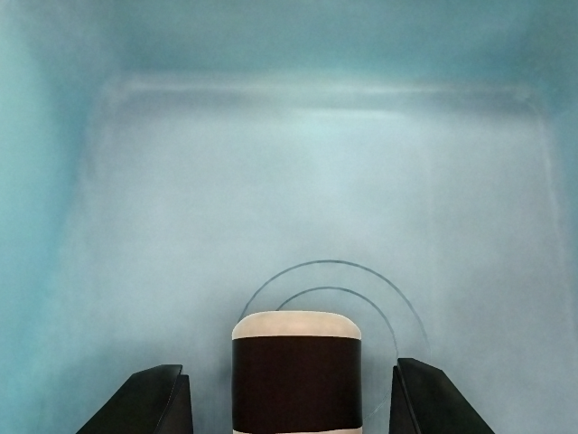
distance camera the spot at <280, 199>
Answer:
15.9 cm
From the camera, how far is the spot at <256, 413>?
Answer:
10.3 cm
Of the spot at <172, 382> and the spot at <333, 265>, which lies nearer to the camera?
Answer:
The spot at <172, 382>
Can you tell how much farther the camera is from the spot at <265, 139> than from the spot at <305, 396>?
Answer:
6.2 cm
